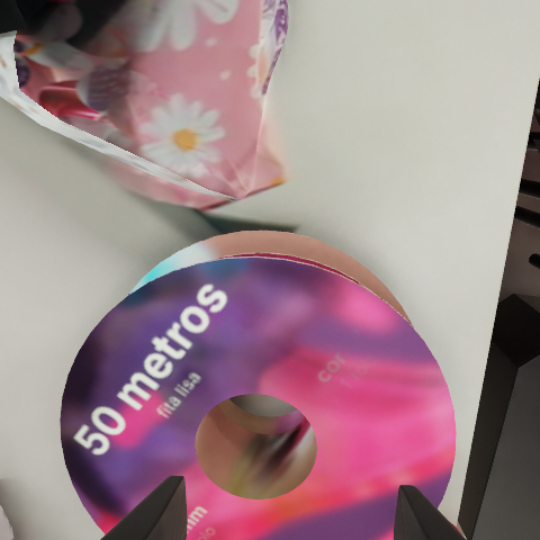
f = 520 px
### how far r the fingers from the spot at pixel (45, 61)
145 mm

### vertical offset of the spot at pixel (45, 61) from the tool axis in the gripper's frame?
83 mm up

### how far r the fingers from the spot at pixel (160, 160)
114 mm

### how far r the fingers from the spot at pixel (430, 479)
60 mm

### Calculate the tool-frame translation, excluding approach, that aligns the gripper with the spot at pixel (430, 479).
38 mm right; 27 mm down

